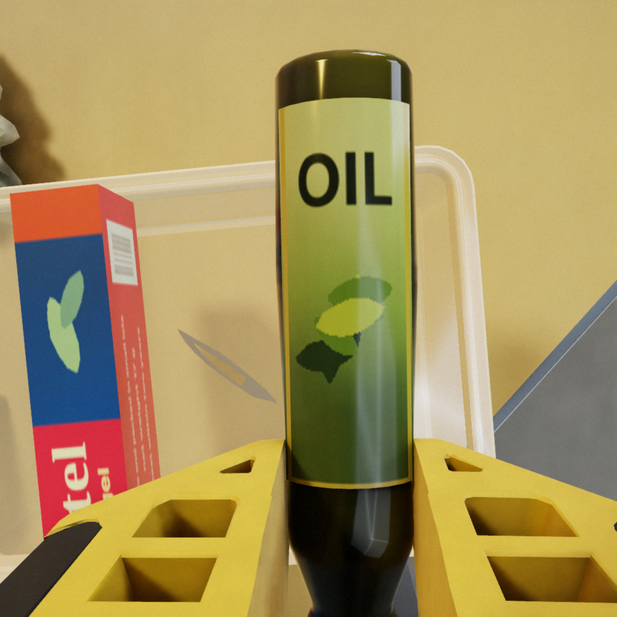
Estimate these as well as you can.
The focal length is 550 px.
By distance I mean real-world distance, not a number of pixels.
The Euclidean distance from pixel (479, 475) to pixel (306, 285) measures 3.7 centimetres.
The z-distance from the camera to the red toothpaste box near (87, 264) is 11.9 centimetres.
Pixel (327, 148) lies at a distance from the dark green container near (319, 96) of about 0.8 centimetres.
